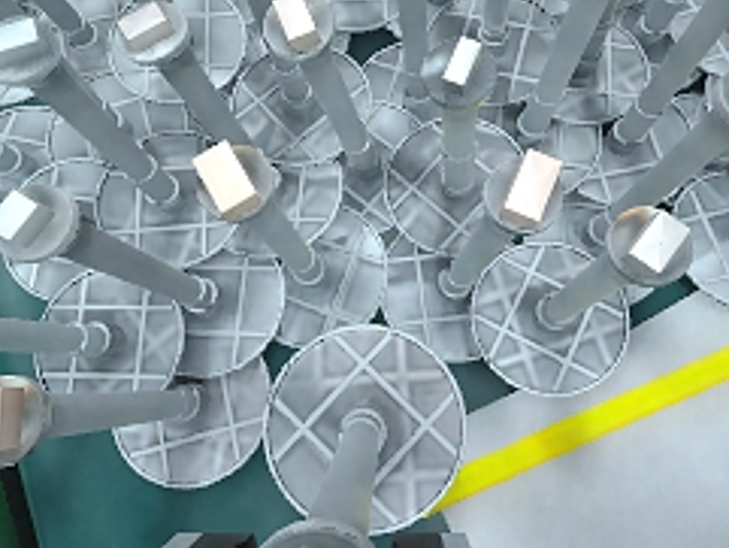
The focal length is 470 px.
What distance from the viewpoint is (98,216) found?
0.312m

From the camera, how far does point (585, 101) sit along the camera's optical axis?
1.001ft

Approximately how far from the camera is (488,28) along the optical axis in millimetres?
296

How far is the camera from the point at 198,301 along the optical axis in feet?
0.899

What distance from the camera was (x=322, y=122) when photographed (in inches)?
12.48

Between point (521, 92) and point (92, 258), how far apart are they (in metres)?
0.270

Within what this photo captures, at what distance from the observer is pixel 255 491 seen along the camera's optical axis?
28.1 centimetres

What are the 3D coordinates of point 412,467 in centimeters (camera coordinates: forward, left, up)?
(21.9, -2.6, -9.1)

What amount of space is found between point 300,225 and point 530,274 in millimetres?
149

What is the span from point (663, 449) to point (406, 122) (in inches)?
10.17

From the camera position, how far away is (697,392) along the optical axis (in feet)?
0.857

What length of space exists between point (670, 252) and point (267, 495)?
0.247m

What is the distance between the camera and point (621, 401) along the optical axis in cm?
26.4

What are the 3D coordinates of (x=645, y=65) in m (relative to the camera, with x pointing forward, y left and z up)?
(0.308, -0.200, 0.146)
